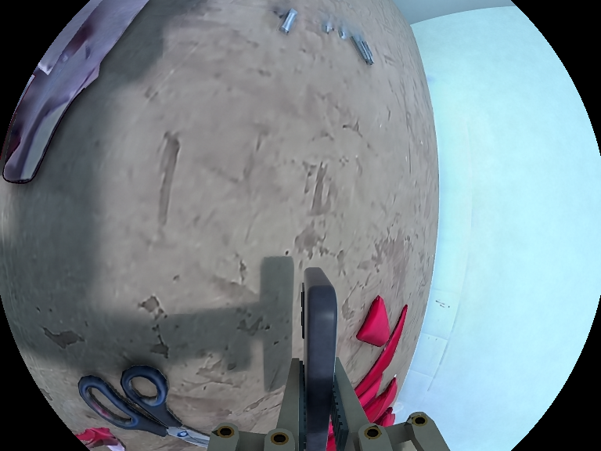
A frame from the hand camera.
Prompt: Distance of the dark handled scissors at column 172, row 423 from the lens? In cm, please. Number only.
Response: 11.7

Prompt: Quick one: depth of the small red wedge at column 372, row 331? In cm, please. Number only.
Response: 34.8

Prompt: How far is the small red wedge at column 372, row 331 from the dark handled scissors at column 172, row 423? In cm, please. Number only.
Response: 34.8

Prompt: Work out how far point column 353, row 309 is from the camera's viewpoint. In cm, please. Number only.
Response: 31.7

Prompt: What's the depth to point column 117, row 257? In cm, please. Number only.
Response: 11.2

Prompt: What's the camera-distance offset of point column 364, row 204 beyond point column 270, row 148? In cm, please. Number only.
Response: 11.8

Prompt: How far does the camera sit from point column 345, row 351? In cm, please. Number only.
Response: 31.6

